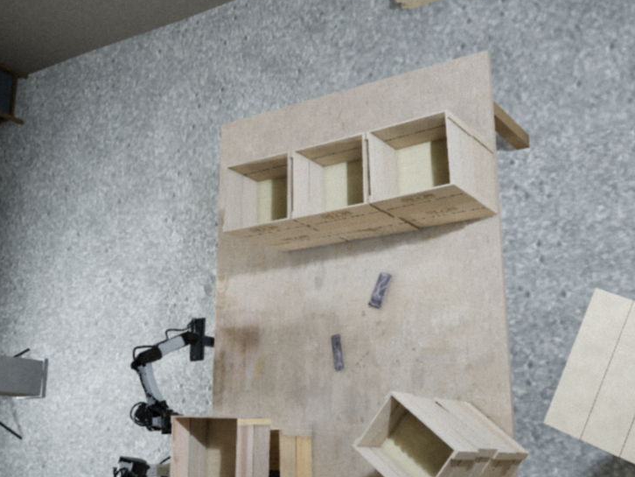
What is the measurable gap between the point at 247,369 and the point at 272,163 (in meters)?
1.002

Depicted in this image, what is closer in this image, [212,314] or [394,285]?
[394,285]

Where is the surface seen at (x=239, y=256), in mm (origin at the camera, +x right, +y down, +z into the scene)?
(-385, 90, 4086)

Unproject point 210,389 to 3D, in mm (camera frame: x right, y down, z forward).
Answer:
(-645, 906, 5001)

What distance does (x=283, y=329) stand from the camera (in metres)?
3.842

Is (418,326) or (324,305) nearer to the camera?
(418,326)

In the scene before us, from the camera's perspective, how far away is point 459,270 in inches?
134.96

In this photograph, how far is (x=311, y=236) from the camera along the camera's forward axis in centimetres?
368.8

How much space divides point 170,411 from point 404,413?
119.4cm

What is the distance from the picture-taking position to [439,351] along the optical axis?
3395 millimetres

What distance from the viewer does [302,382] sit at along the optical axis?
12.210ft

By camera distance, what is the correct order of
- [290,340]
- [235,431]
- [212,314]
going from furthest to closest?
[212,314], [290,340], [235,431]

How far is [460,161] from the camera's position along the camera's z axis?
3.129 m

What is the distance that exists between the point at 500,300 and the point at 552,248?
88.4 centimetres

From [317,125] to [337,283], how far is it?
2.613 feet

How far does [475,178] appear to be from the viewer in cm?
325.1

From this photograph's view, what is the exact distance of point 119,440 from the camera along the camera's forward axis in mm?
5305
